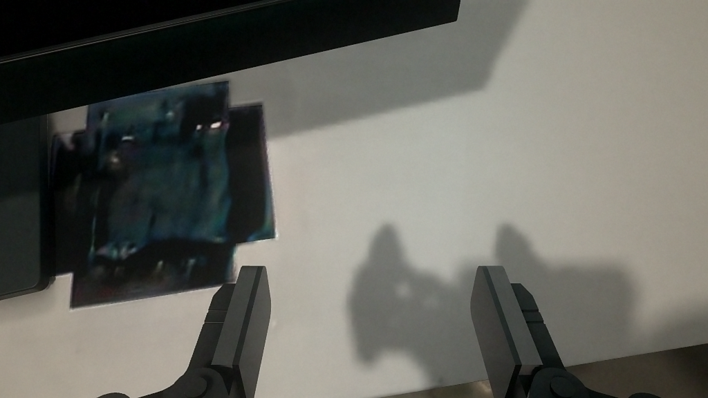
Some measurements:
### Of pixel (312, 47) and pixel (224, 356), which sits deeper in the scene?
Pixel (312, 47)

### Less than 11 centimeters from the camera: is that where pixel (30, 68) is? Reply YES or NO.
NO

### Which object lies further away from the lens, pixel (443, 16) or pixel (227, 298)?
Pixel (443, 16)

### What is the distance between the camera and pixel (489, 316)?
13.0 centimeters

